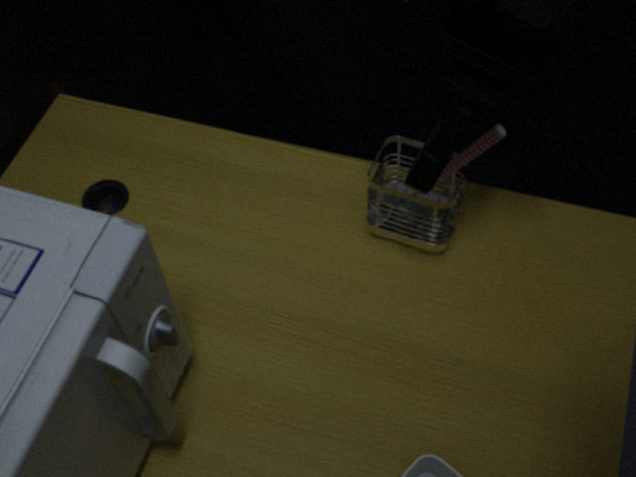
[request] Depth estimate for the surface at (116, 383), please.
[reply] about 70.5 centimeters
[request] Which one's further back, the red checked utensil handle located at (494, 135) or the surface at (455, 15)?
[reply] the red checked utensil handle located at (494, 135)
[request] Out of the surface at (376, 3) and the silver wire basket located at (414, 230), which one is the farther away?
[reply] the silver wire basket located at (414, 230)
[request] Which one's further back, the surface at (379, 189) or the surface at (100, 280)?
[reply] the surface at (379, 189)
